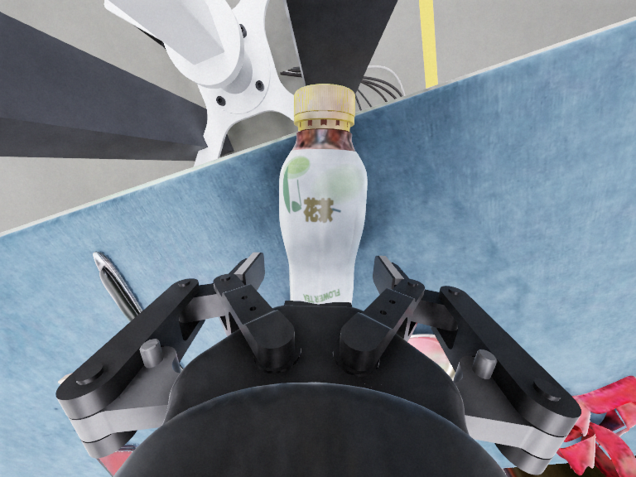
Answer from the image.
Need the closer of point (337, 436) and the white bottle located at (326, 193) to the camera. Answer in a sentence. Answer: That would be point (337, 436).
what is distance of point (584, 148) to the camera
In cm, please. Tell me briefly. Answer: About 15.4 centimetres from the camera.
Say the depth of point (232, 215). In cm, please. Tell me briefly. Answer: Approximately 18.3 centimetres.
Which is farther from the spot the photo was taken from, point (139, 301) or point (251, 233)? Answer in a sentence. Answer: Point (139, 301) is farther.
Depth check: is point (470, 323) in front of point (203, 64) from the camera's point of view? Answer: yes
